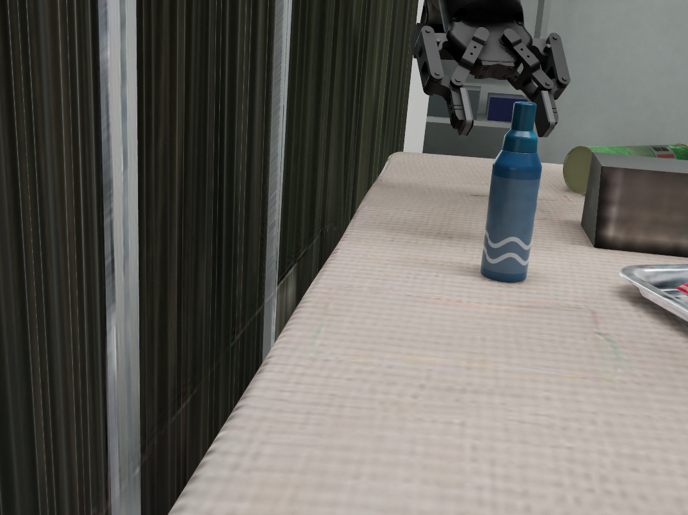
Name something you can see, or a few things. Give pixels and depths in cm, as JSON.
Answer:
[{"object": "dark box", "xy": [661, 199], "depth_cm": 72.5}, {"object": "blue bottle", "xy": [507, 173], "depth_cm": 60.1}]

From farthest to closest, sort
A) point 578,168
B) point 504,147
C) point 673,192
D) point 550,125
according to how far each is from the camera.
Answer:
point 578,168 → point 673,192 → point 550,125 → point 504,147

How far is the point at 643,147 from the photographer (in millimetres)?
1046

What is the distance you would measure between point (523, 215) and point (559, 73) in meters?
0.158

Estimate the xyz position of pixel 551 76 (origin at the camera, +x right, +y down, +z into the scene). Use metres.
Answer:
(0.196, -0.171, 0.698)

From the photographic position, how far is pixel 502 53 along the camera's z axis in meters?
0.675

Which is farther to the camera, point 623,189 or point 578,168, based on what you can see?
point 578,168

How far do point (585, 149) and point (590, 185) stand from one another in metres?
0.219

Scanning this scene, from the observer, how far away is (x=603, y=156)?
31.25 inches

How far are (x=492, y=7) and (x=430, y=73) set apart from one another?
0.095m

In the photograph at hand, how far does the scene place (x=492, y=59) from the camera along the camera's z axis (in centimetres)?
66.9

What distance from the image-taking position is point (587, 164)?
1004 millimetres

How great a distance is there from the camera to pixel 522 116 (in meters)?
0.596

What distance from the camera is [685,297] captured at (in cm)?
61.1

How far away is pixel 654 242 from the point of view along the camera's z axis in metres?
0.738

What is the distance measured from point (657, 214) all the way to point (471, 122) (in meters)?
0.233

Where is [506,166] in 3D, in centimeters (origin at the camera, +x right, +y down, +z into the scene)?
(13.2, -7.4, 60.1)

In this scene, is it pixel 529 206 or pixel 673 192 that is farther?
pixel 673 192
